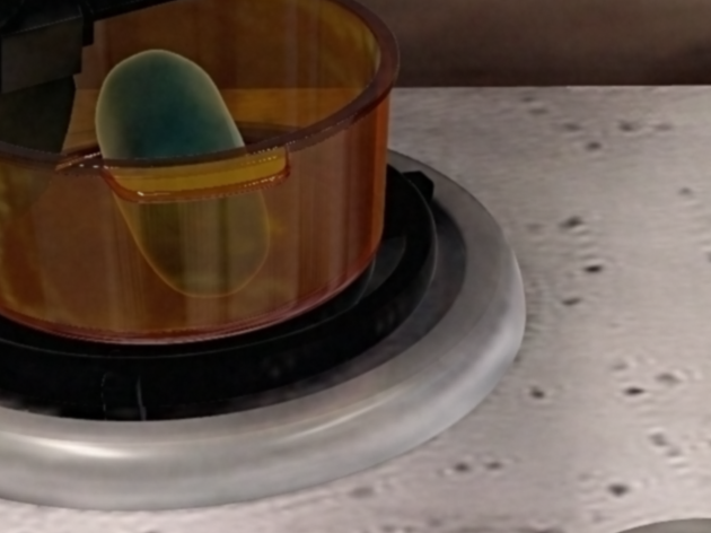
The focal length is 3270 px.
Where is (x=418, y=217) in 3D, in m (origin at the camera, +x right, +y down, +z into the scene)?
(0.012, -0.009, 0.622)

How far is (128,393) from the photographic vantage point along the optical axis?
573mm

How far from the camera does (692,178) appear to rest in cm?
67.2

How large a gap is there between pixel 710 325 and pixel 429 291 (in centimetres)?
5.4

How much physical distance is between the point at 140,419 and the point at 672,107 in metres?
0.17

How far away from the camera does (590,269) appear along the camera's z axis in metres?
0.64

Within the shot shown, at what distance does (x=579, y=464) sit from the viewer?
22.71 inches

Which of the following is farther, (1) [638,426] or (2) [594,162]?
(2) [594,162]

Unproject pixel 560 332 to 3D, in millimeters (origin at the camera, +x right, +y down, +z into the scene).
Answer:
(39, 12, 618)

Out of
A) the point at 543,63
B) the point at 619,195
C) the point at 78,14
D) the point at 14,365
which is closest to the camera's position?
the point at 78,14

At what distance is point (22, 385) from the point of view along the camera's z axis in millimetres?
583

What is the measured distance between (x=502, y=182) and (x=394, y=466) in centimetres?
11.2

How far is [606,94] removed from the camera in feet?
2.33

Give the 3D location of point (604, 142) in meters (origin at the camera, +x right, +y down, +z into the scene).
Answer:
(0.052, -0.026, 0.688)

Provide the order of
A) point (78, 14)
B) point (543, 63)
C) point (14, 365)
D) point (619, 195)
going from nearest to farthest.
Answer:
point (78, 14) < point (14, 365) < point (619, 195) < point (543, 63)

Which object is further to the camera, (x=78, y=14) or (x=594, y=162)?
(x=594, y=162)

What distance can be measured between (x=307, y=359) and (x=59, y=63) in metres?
0.07

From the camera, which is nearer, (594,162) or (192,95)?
(192,95)

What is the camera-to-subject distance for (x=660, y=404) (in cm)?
59.4

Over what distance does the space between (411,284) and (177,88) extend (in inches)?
2.21

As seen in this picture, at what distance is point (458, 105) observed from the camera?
707mm

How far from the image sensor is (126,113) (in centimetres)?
59.3
